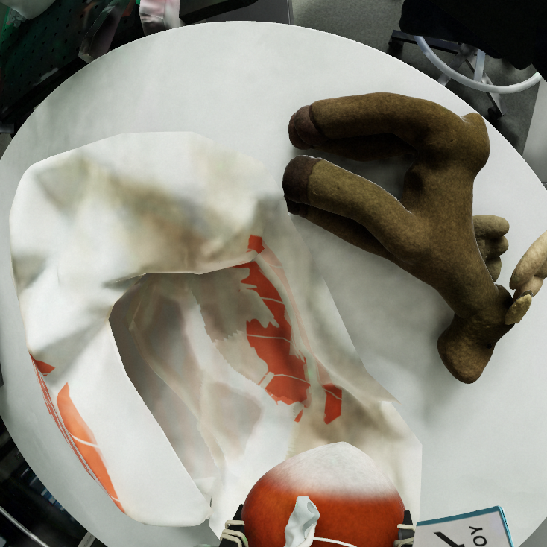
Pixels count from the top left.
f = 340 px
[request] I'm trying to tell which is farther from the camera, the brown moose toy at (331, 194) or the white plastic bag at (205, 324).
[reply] the white plastic bag
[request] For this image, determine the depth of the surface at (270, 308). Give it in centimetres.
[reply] 26.1 cm
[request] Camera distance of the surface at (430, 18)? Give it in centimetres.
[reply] 44.1 cm
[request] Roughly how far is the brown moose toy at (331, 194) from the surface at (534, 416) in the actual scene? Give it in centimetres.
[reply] 27.8 cm
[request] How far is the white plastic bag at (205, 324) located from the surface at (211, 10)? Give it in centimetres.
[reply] 31.6 cm
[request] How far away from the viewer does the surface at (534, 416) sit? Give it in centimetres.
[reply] 22.6 cm
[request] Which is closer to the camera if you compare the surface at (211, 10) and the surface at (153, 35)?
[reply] the surface at (153, 35)
